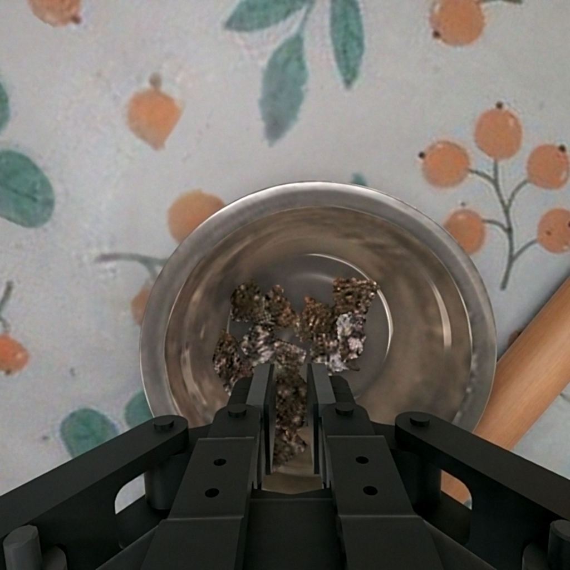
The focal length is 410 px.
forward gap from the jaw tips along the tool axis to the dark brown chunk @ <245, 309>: 0.045 meters
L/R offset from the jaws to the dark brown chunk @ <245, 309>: Left by 0.021 meters
